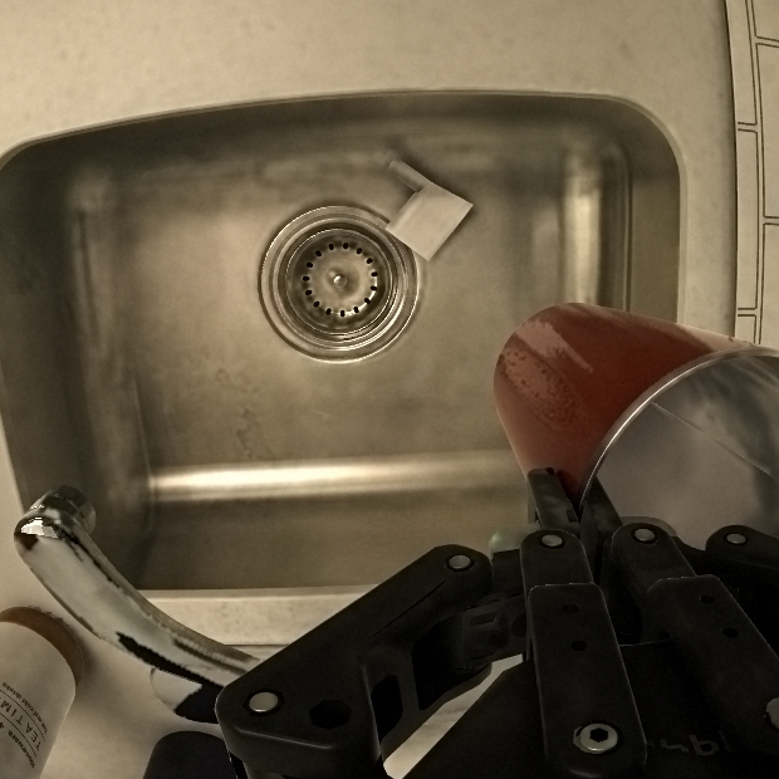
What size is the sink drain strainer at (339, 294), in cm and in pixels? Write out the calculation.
Real size ~ 8.0 cm
Edges: (339, 227), (339, 335)
Size in pixels = 335 - 227 = 108 px
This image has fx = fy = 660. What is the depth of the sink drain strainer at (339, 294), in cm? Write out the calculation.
Depth = focal length * real size / size in pixels = 660 * 8.0 / 108 = 48.9 cm
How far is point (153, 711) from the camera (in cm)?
39.5
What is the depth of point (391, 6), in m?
0.262
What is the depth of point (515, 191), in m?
0.438
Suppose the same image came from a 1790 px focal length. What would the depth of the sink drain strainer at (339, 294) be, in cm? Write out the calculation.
Depth = focal length * real size / size in pixels = 1790 * 8.0 / 108 = 132.6 cm
